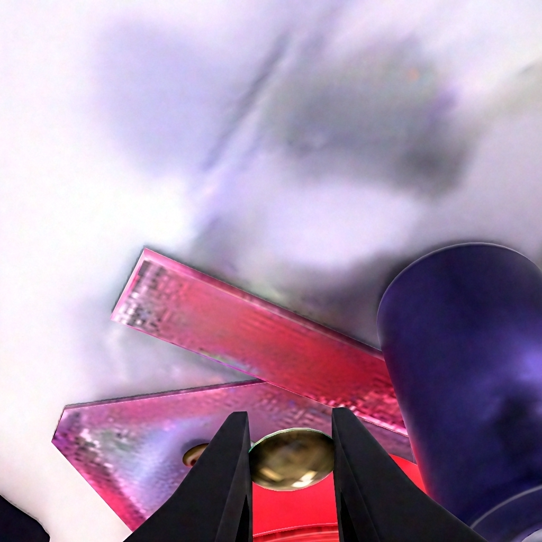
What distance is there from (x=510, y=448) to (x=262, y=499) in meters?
0.115

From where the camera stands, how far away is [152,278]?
0.201 m

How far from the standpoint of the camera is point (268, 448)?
108 millimetres

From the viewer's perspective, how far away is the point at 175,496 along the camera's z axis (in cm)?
8.0

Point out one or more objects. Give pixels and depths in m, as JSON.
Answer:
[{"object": "red strip", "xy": [361, 381], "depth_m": 0.227}, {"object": "metal button", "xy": [305, 463], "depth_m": 0.110}]

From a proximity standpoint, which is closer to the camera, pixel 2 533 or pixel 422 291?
pixel 422 291

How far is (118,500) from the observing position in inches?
10.55

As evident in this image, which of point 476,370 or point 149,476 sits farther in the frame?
point 149,476

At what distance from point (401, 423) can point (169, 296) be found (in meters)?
0.104

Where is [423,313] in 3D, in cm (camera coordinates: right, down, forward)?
(4.5, 1.2, 18.2)

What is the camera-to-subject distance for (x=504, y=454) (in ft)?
0.447

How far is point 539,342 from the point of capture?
15.8cm

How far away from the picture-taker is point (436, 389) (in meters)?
0.162

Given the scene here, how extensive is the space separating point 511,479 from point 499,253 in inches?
3.16

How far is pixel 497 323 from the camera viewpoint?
0.541 feet

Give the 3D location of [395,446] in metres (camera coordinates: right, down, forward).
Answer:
(0.050, 0.071, 0.251)

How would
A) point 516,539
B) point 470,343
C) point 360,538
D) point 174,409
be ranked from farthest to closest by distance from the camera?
point 174,409 → point 470,343 → point 516,539 → point 360,538
